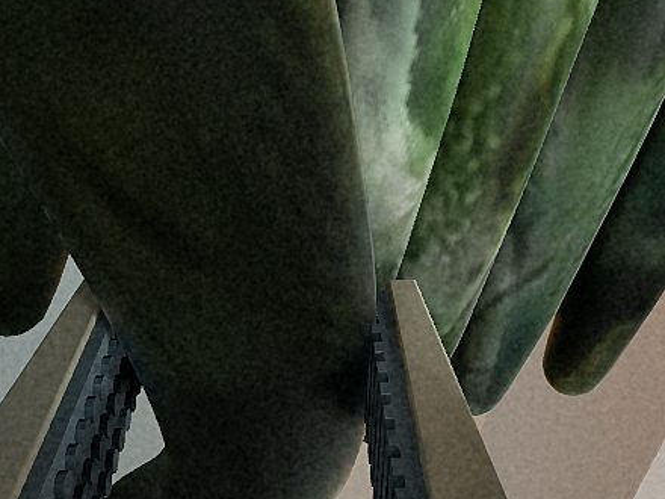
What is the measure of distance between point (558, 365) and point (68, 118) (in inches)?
10.35

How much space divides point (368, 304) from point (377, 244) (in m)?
0.106

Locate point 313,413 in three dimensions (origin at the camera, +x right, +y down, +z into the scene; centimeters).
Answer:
(-0.2, 2.1, 9.6)

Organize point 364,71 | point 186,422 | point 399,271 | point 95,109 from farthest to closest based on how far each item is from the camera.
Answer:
point 399,271
point 364,71
point 186,422
point 95,109

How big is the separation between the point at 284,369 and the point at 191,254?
23 millimetres

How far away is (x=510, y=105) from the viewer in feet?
0.621

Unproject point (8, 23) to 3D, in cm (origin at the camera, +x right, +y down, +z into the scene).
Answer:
(-2.3, -1.6, 5.2)

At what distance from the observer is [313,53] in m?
0.065

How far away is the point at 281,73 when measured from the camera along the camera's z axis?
6.2 centimetres

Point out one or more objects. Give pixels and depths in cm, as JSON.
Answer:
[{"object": "dark green cucumber", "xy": [168, 150], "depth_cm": 6.0}]

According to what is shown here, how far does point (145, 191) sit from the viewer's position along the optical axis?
0.063m

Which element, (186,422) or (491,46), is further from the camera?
(491,46)

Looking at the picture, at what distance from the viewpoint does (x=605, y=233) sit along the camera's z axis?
0.847 feet

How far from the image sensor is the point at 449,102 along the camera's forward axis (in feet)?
0.605

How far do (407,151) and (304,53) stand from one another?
4.84 inches

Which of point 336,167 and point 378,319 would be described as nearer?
point 336,167

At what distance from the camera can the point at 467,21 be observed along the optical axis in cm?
17.1

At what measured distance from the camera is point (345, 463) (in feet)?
0.385
